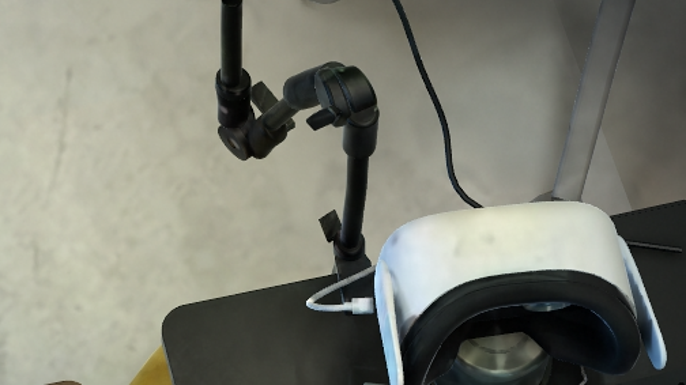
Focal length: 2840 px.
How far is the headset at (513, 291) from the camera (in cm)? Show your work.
Real span ≈ 18.4 cm
Endpoints: (375, 298), (643, 285)
Apparent span = √((643 - 375)² + (298 - 285)²) = 268 px
Depth = focal length × real span / apparent span = 2840 × 18.4 / 268 = 195.0 cm
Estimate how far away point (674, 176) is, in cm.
294.9
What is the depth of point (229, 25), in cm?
192.9
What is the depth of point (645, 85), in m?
2.999
